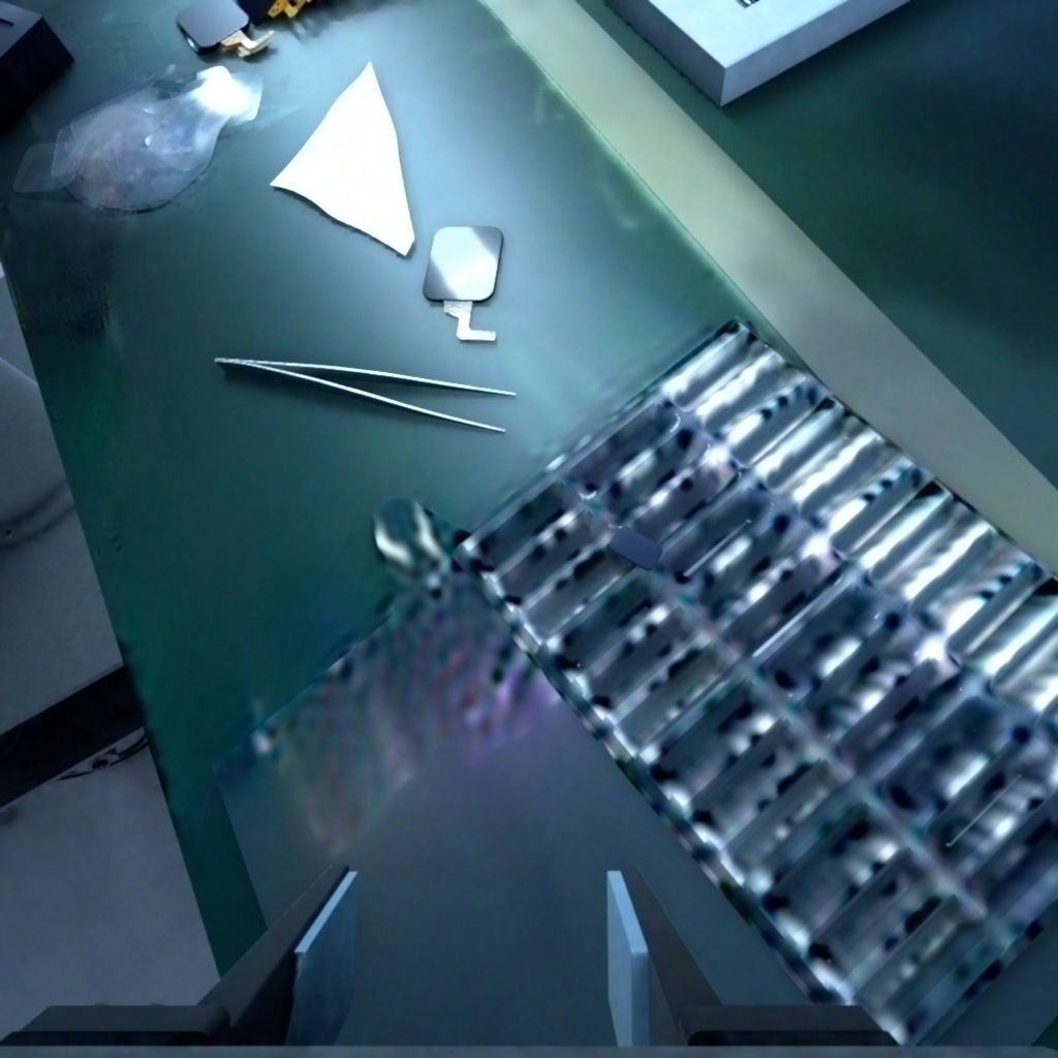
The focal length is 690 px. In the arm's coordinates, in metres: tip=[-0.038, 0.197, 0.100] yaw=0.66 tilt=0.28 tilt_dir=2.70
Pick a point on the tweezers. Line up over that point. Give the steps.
Tweezers: pixel (267, 368)
Going straight down, the gripper lands at: (527, 889)
Gap right in the image ≈ -0.118 m
Gap up in the image ≈ 0.212 m
Image right, in the arm's axes = (cos(yaw), sin(yaw)) = (cos(0.66), sin(0.66)) = (0.790, 0.613)
Image up, in the arm's axes = (-sin(yaw), cos(yaw)) = (-0.613, 0.790)
Move = gap right × image right + gap up × image up = -0.118 × (0.790, 0.613) + 0.212 × (-0.613, 0.790) = (-0.223, 0.095) m
New position = tip + move = (-0.038, 0.197) + (-0.223, 0.095) = (-0.261, 0.292) m
Length of the move = √((-0.223)² + 0.095²) = 0.242 m
Already lined up (within 0.02 m)? 0.242 ≥ 0.02, so no
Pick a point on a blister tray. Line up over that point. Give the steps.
Blister tray: pixel (848, 707)
Going straight down, the gripper lands at: (527, 889)
Gap right in the image ≈ 0.111 m
Gap up in the image ≈ 0.057 m
Image right, in the arm's axes = (cos(yaw), sin(yaw)) = (cos(0.66), sin(0.66)) = (0.790, 0.613)
Image up, in the arm's axes = (-sin(yaw), cos(yaw)) = (-0.613, 0.790)
Move = gap right × image right + gap up × image up = 0.111 × (0.790, 0.613) + 0.057 × (-0.613, 0.790) = (0.053, 0.113) m
New position = tip + move = (-0.038, 0.197) + (0.053, 0.113) = (0.015, 0.310) m
Length of the move = √(0.053² + 0.113²) = 0.125 m
Already lined up (within 0.02 m)? 0.125 ≥ 0.02, so no
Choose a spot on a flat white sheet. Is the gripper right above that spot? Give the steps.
Flat white sheet: pixel (355, 141)
Going straight down, the gripper lands at: (527, 889)
Gap right in the image ≈ -0.091 m
Gap up in the image ≈ 0.356 m
Image right, in the arm's axes = (cos(yaw), sin(yaw)) = (cos(0.66), sin(0.66)) = (0.790, 0.613)
Image up, in the arm's axes = (-sin(yaw), cos(yaw)) = (-0.613, 0.790)
Move = gap right × image right + gap up × image up = -0.091 × (0.790, 0.613) + 0.356 × (-0.613, 0.790) = (-0.290, 0.225) m
New position = tip + move = (-0.038, 0.197) + (-0.290, 0.225) = (-0.328, 0.422) m
Length of the move = √((-0.290)² + 0.225²) = 0.367 m
Lined up (within 0.02 m)? 0.367 ≥ 0.02, so no
